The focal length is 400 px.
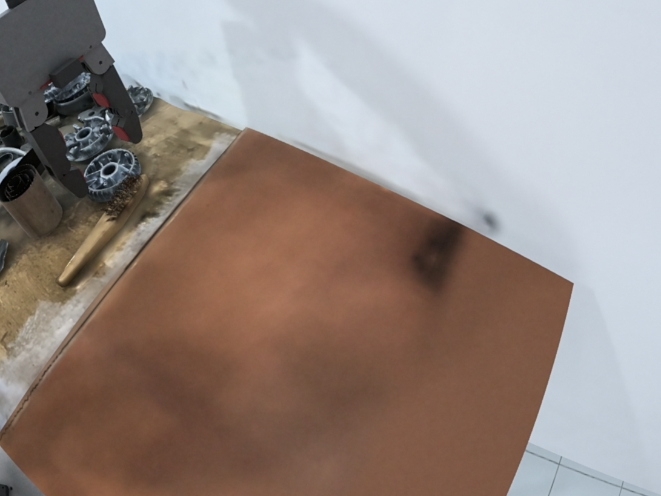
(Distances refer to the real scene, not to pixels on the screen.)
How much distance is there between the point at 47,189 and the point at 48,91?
28.6 centimetres

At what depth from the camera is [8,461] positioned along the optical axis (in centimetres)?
73.3

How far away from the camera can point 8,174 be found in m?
0.479

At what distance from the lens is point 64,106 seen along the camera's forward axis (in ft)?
2.182

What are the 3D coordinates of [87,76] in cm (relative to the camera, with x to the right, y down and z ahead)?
(-51.6, -36.3, 68.2)

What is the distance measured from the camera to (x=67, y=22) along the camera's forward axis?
0.381 metres

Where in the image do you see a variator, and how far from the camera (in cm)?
[96,134], 62.1 cm

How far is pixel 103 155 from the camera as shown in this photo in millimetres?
598

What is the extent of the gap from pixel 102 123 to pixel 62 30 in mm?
275

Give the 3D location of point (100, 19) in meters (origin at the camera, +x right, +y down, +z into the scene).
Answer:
(-0.318, -0.316, 0.423)

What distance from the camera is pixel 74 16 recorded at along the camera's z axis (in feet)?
1.266

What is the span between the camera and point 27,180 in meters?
0.503

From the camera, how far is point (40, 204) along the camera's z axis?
1.623ft

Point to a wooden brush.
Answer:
(114, 214)

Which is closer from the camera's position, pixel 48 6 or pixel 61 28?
pixel 48 6

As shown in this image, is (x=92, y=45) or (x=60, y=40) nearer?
(x=60, y=40)

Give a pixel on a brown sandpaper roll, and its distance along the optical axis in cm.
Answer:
(35, 197), 48.1 cm

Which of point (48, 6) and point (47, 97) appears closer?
point (48, 6)

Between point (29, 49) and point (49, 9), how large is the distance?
58 millimetres

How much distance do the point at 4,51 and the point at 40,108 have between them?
9.7cm
